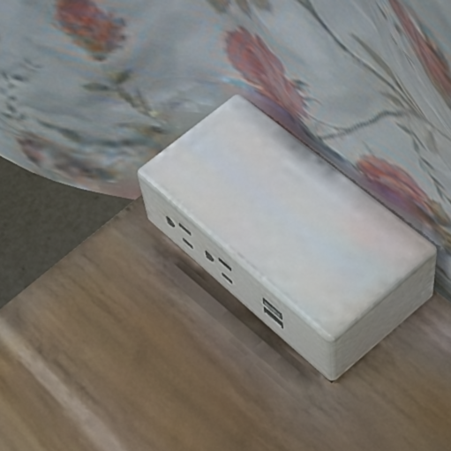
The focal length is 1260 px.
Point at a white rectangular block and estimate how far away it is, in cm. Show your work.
Pixel: (338, 279)
Endpoints: (182, 136), (396, 326)
Apparent size = sqrt((396 - 182)**2 + (326 - 136)**2) = 286 px
Physical size ~ 14.4 cm
Depth = focal length * physical size / apparent size = 1260 * 14.4 / 286 = 63.4 cm
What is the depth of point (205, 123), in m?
0.648
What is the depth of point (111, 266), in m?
0.669
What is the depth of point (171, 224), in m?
0.645
